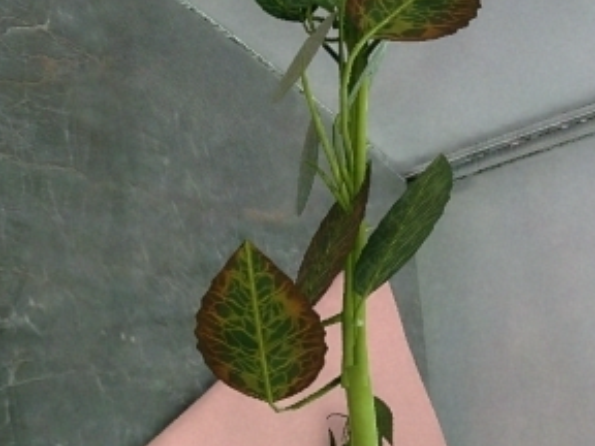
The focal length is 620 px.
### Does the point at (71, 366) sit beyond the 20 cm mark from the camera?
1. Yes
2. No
1

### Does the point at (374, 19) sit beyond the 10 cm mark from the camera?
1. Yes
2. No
1

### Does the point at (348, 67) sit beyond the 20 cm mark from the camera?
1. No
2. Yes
1

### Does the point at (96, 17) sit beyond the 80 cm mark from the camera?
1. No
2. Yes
1

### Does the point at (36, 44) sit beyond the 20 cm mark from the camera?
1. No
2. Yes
2

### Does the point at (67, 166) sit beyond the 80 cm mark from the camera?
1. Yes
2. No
2

